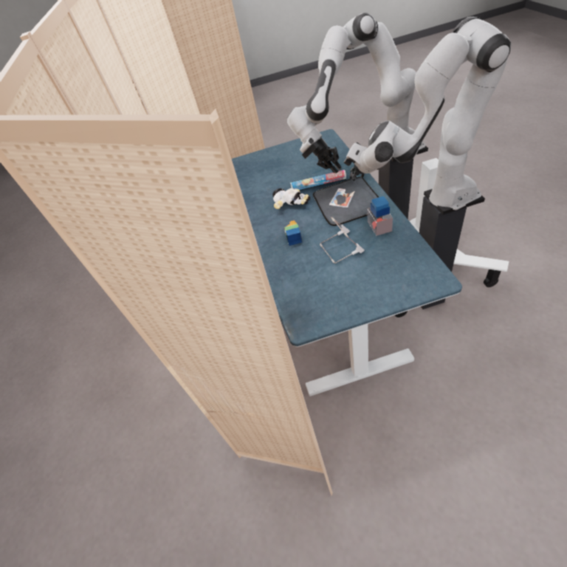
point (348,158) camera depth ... 5.0 feet
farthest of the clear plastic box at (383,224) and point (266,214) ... point (266,214)
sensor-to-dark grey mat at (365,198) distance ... 6.1 feet
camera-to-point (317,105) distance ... 5.4 feet
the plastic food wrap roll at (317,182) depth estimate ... 6.5 feet
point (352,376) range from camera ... 6.7 feet
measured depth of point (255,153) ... 7.7 feet
